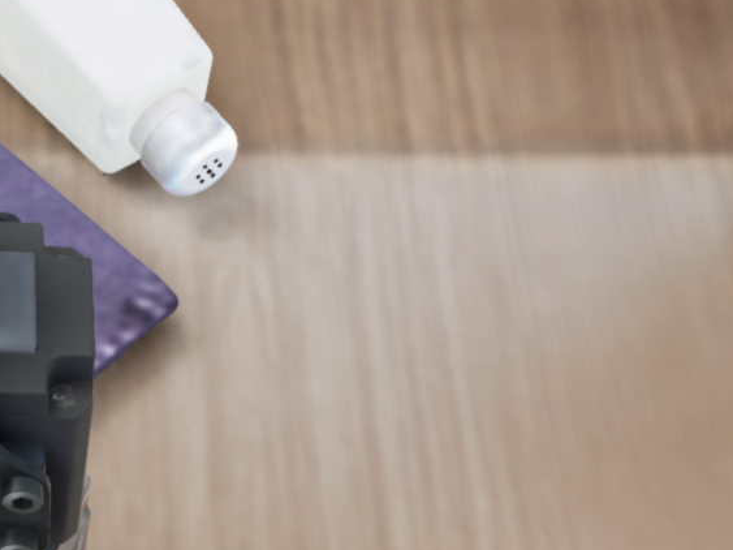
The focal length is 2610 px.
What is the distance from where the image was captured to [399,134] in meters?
0.635

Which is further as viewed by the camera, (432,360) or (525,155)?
(525,155)

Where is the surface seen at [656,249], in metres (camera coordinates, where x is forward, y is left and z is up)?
(0.624, -0.069, 0.006)

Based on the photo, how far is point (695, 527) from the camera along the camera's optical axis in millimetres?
576

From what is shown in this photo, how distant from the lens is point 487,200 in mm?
626

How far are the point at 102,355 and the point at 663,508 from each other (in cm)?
12.8

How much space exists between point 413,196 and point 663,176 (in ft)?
0.208

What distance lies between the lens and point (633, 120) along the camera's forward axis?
25.56 inches

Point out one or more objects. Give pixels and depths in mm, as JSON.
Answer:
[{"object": "white container", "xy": [99, 25], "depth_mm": 600}]

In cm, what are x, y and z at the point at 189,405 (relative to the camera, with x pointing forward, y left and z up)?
(57.7, 3.9, -2.9)

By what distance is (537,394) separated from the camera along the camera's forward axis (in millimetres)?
592

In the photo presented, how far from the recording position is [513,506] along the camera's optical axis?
57.2cm

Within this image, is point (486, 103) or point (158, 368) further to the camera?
point (486, 103)

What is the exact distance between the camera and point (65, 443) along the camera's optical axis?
0.336 metres

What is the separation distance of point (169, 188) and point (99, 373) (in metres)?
0.052

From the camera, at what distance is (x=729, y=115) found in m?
0.655

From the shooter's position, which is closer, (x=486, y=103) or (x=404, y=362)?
(x=404, y=362)

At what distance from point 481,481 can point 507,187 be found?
86mm
